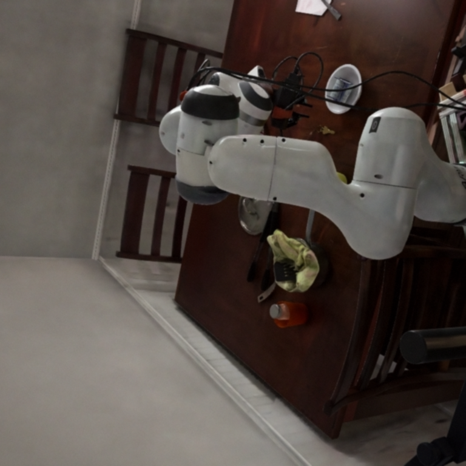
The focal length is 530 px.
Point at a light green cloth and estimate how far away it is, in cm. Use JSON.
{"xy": [286, 247], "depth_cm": 153.8}
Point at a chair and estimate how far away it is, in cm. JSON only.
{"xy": [139, 191], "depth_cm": 231.8}
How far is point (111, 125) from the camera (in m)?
2.513
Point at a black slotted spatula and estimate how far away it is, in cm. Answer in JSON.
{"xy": [280, 278], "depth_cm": 156.2}
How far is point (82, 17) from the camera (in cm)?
230.1
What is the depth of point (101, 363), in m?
1.681
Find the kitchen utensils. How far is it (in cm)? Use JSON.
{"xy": [251, 272], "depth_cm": 181.7}
